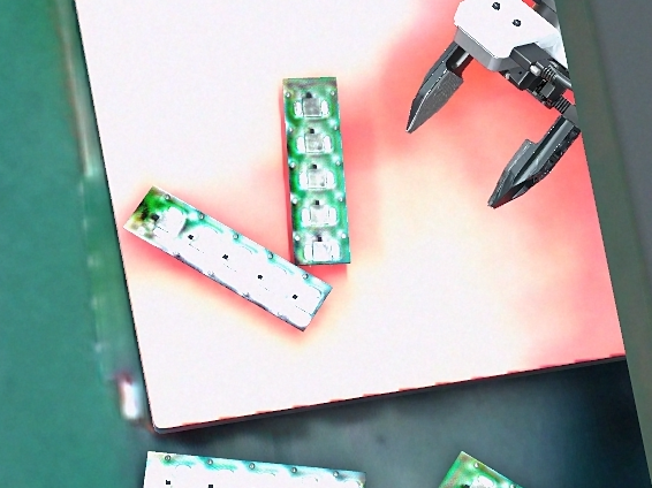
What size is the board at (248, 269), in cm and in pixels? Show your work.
Physical size ≈ 15.4 cm
Edges: (138, 205), (317, 309)
Size in pixels = √((317 - 138)² + (309 - 205)²) = 207 px
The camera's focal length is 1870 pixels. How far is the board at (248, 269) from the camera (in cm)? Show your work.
Distance from the camera = focal length × physical size / size in pixels = 1870 × 15.4 / 207 = 139.1 cm
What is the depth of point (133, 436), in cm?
134.9
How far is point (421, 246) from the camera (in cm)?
140.5
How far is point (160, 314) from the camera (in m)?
1.373
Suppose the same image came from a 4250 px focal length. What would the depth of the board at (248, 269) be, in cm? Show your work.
Distance from the camera = focal length × physical size / size in pixels = 4250 × 15.4 / 207 = 316.2 cm
